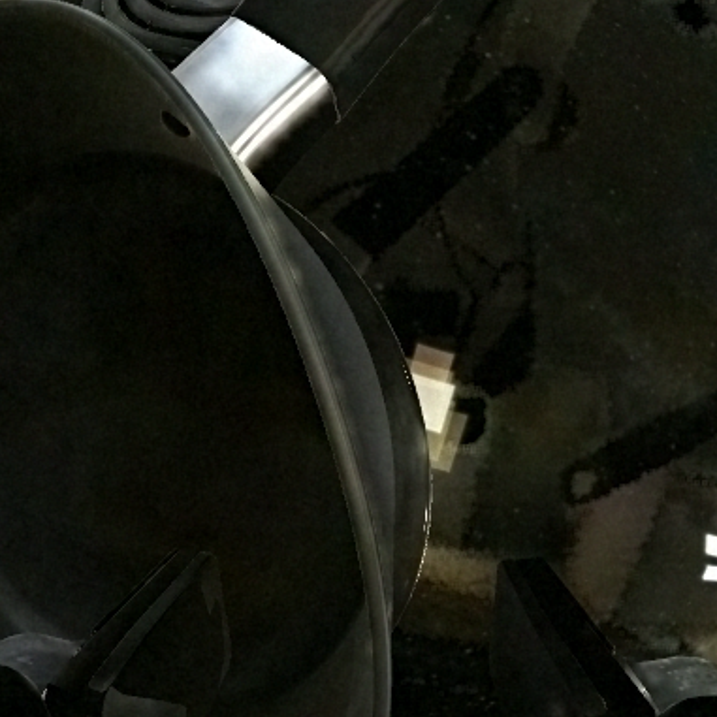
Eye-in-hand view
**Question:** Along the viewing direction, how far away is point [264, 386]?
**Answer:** About 13.2 centimetres

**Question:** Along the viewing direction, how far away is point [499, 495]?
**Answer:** About 14.4 centimetres

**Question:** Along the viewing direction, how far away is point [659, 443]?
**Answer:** About 14.0 centimetres

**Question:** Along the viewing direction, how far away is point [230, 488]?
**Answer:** About 13.3 centimetres

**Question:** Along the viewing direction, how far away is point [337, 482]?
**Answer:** About 13.0 centimetres

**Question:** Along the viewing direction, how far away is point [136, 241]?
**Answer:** About 13.5 centimetres

